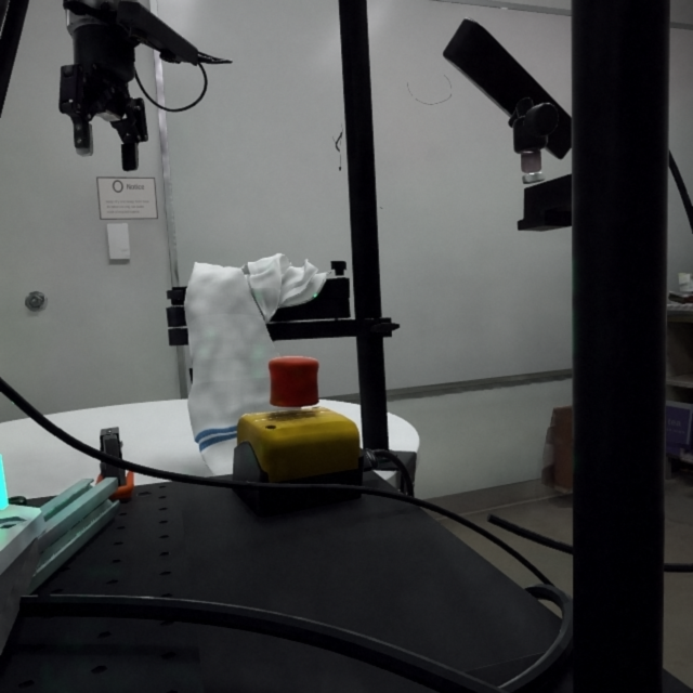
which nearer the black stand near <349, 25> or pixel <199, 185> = the black stand near <349, 25>
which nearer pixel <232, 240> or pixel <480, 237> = pixel <232, 240>
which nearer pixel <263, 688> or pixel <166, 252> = pixel <263, 688>
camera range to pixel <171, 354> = 2.1 m
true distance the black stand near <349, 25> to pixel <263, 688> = 0.7 m
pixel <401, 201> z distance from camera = 2.4 m
